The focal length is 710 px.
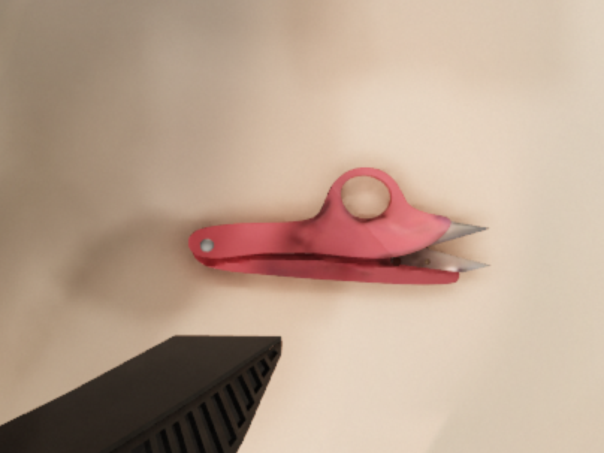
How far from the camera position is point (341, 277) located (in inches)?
11.32

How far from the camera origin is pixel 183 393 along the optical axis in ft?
0.51

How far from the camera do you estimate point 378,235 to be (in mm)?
286

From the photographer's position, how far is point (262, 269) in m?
0.29
